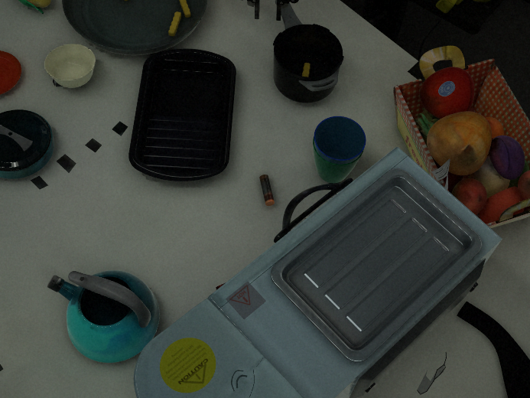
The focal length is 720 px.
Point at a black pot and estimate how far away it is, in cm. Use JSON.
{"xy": [326, 50], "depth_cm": 123.4}
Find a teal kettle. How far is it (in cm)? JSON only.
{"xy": [115, 327], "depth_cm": 92.8}
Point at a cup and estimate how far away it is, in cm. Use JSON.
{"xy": [334, 140], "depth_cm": 113.3}
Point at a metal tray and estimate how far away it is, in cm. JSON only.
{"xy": [392, 239], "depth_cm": 87.4}
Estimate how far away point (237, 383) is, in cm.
76.4
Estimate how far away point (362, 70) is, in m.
1.263
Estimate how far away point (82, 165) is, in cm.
112.4
